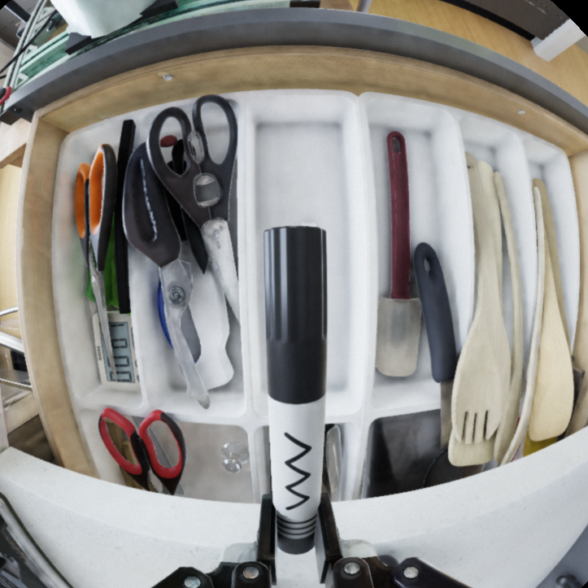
In the photo, the black handled scissors at pixel (153, 218) is found to the left of the gripper.
Measured along the approach axis, the fingertips are short of the wooden fork at pixel (491, 388) by 9 centimetres.
For the TCP to aim directly at the dark red handled spatula at pixel (393, 347), the required in-plane correction is 10 centimetres to the right and 4 centimetres up.
